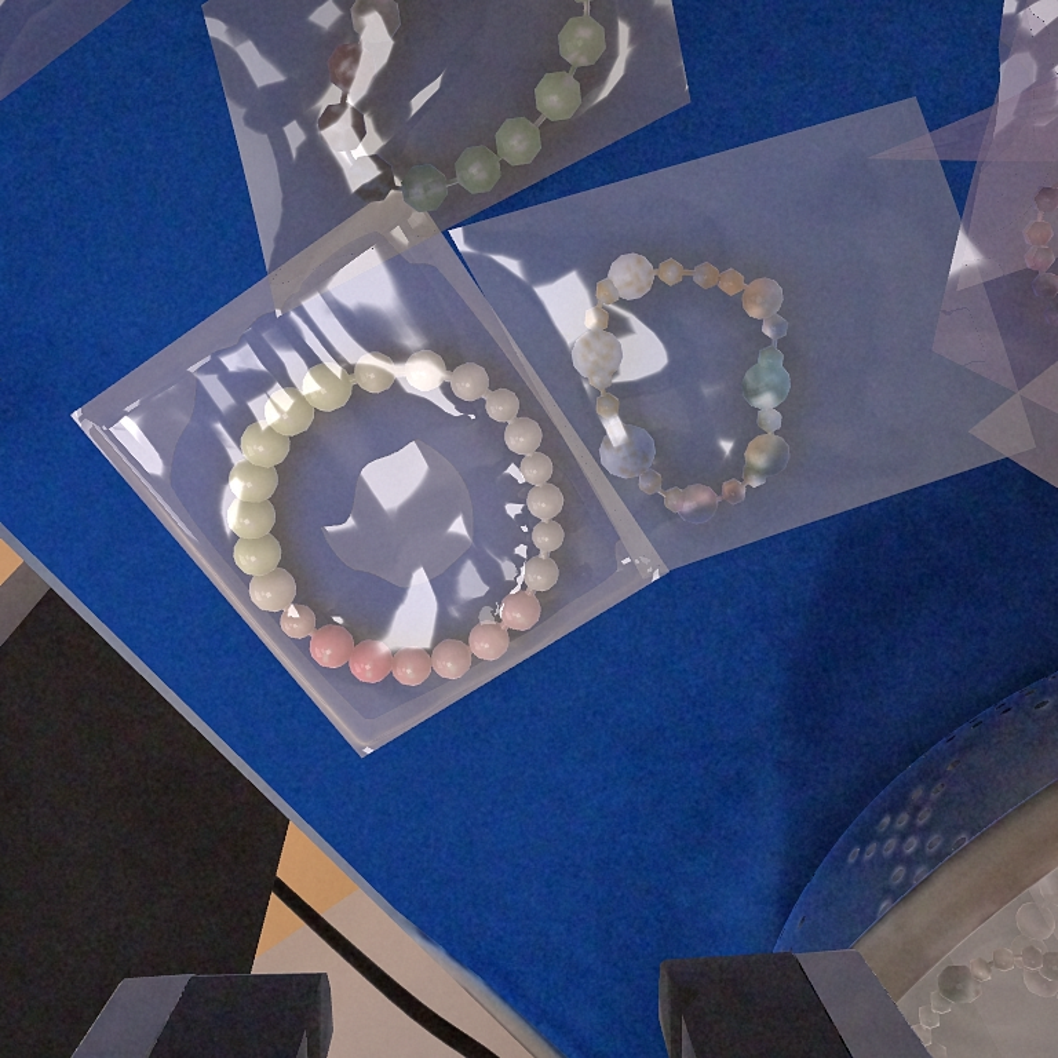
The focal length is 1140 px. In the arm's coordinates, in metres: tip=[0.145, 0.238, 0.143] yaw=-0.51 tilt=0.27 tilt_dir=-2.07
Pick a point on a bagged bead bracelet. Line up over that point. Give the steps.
Bagged bead bracelet: at (650, 294)
Spot straight below the gripper: (486, 488)
Offset right in the picture ≈ 0.030 m
Offset up in the picture ≈ 0.035 m
Picture right, in the arm's axes = (cos(yaw), sin(yaw)) = (cos(-0.51), sin(-0.51)) = (0.873, -0.488)
Picture up, in the arm's axes = (-sin(yaw), cos(yaw)) = (0.488, 0.873)
Move = offset right × picture right + offset up × picture up = 0.030 × (0.873, -0.488) + 0.035 × (0.488, 0.873) = (0.043, 0.016) m
Goal = tip + move = (0.145, 0.238) + (0.043, 0.016) = (0.188, 0.254) m
Length of the move = √(0.043² + 0.016²) = 0.046 m
Lined up already (within 0.02 m)? 0.046 ≥ 0.02, so no
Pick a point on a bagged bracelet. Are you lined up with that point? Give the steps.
Bagged bracelet: at (1020, 117)
Spot straight below the gripper: (486, 488)
Offset right in the picture ≈ 0.085 m
Offset up in the picture ≈ 0.063 m
Picture right, in the arm's axes = (cos(yaw), sin(yaw)) = (cos(-0.51), sin(-0.51)) = (0.873, -0.488)
Picture up, in the arm's axes = (-sin(yaw), cos(yaw)) = (0.488, 0.873)
Move = offset right × picture right + offset up × picture up = 0.085 × (0.873, -0.488) + 0.063 × (0.488, 0.873) = (0.105, 0.014) m
Goal = tip + move = (0.145, 0.238) + (0.105, 0.014) = (0.250, 0.252) m
Length of the move = √(0.105² + 0.014²) = 0.106 m
Lined up (within 0.02 m)? 0.106 ≥ 0.02, so no
